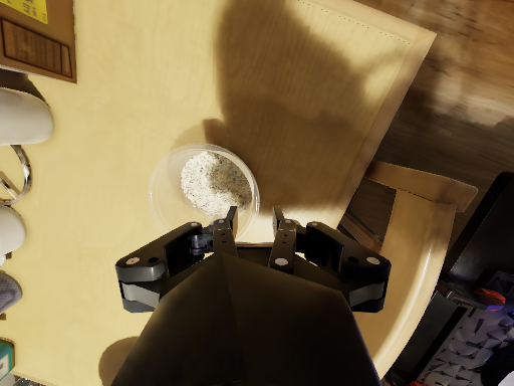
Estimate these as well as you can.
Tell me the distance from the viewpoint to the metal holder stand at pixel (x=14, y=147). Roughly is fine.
approximately 13 in

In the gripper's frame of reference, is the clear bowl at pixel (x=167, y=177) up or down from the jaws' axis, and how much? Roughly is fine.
up by 1 in

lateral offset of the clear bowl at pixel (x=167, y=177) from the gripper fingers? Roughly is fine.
left by 5 in

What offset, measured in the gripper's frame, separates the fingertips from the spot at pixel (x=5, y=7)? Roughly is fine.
left by 10 in, up by 8 in, forward by 2 in

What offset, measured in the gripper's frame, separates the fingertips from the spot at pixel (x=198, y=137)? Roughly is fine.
left by 3 in, up by 3 in, forward by 5 in

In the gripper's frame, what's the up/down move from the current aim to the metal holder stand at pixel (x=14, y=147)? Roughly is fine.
up by 2 in

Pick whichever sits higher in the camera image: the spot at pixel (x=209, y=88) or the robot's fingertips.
the spot at pixel (x=209, y=88)

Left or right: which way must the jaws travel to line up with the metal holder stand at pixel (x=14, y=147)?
left

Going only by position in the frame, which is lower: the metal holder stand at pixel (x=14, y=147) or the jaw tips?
the jaw tips

